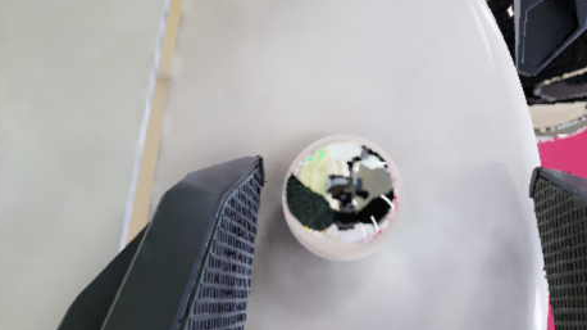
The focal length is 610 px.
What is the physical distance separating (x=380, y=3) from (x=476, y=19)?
0.020 metres

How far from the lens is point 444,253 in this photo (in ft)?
0.351

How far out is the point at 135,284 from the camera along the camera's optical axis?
62mm

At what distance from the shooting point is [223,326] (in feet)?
0.246

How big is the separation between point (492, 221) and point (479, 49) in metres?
0.035

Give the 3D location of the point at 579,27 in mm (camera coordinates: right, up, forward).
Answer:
(78, 37, 163)

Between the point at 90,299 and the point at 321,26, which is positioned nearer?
the point at 90,299

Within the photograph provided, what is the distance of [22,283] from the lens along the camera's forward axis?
0.348 feet

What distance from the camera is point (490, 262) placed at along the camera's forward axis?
0.106 metres

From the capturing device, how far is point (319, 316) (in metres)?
0.105

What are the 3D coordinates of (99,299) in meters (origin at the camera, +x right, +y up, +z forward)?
(-0.021, -0.015, 0.069)

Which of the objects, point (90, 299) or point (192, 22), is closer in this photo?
point (90, 299)

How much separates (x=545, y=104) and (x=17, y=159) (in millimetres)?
145

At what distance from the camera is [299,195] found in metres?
0.095

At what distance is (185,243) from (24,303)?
0.052 metres

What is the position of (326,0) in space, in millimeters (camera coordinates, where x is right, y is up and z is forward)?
(7, 34, 124)

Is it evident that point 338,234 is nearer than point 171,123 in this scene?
Yes

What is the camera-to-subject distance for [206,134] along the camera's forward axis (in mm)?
116

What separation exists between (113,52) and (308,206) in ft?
0.178

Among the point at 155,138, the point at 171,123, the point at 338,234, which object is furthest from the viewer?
the point at 155,138

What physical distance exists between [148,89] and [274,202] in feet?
0.107

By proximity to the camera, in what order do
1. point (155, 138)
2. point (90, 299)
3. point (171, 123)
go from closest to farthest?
1. point (90, 299)
2. point (171, 123)
3. point (155, 138)

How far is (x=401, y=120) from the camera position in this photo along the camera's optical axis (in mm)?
115
